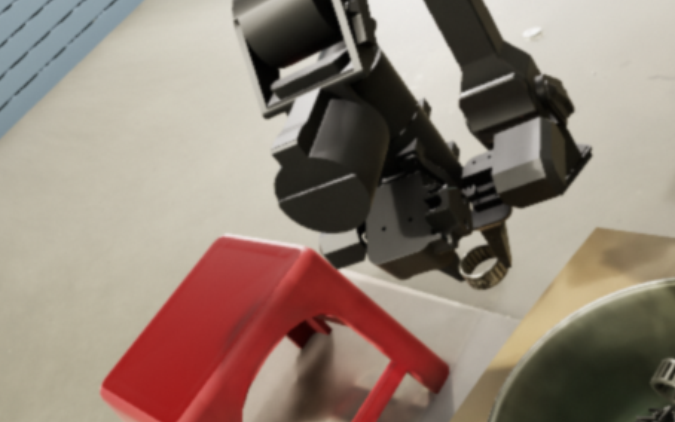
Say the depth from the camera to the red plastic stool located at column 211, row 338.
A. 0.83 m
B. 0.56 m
A

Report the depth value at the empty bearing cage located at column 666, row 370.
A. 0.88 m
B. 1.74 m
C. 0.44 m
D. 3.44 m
C

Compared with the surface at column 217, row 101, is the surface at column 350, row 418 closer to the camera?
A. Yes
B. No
A

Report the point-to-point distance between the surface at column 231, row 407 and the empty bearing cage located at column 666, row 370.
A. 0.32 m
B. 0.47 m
B

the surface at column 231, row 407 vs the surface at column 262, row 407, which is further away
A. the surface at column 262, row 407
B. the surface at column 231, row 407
A

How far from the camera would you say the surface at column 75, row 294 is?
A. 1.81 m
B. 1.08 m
A

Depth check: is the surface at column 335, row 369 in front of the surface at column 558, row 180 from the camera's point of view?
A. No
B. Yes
A

